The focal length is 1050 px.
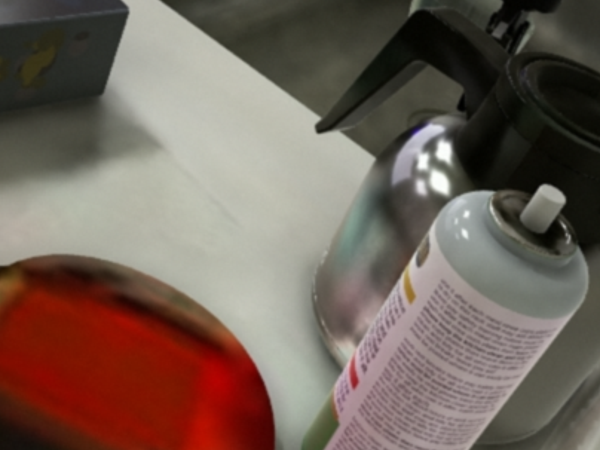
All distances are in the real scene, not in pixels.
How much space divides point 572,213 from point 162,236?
23.1 centimetres

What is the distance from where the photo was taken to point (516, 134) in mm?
502

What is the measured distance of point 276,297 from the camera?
598mm

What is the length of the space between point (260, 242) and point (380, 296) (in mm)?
116

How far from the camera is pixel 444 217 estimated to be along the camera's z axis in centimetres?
42.1

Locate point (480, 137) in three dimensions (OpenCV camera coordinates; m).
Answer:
(0.090, -0.044, 0.523)

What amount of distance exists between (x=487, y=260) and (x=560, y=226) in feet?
0.139

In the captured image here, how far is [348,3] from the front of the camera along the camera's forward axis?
1.267 meters

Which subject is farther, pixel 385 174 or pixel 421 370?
pixel 385 174

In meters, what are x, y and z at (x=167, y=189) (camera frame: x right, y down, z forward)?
(-0.080, -0.022, 0.634)

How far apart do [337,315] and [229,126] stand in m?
0.197

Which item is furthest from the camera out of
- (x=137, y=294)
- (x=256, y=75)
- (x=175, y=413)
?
(x=256, y=75)

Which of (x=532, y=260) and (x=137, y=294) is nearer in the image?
(x=532, y=260)

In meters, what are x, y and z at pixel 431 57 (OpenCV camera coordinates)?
(0.072, -0.092, 0.573)

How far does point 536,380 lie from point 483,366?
0.408ft

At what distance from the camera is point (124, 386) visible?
474mm

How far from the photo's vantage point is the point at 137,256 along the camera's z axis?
579mm

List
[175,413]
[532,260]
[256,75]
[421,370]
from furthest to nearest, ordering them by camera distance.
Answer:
[256,75] → [175,413] → [421,370] → [532,260]

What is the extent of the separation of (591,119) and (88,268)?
0.860ft

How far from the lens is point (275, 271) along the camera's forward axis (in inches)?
24.21

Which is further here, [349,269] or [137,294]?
[349,269]

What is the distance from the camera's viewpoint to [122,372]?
48.0 centimetres

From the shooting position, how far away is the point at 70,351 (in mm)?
472
